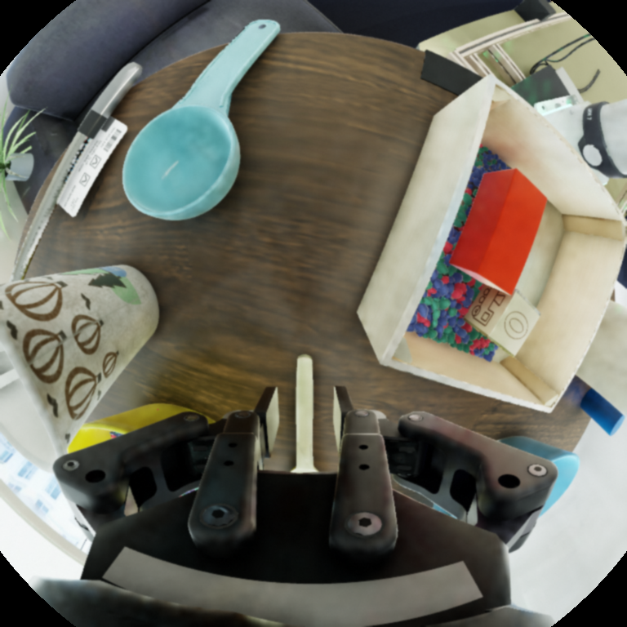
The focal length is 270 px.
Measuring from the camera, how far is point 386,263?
0.13 meters

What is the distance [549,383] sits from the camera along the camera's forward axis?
123mm

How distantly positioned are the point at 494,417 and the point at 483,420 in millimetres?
12

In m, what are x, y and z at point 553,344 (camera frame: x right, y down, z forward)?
(0.158, 0.021, 0.129)

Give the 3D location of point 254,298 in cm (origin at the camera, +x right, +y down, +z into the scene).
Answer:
(-3.5, -0.9, 15.6)

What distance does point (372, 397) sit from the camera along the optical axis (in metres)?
0.18

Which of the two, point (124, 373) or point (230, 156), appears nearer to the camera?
point (230, 156)

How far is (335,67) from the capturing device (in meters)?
0.11

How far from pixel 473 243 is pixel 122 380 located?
259 mm

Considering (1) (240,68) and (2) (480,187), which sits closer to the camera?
(1) (240,68)

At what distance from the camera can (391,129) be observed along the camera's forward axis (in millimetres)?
124

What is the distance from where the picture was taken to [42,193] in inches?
4.94

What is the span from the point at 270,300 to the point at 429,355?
0.09 metres

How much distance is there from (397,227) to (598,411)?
1.021 feet

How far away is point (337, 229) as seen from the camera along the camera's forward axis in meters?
0.14

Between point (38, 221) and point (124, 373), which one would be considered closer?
point (38, 221)

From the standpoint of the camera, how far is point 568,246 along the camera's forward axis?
0.13 meters
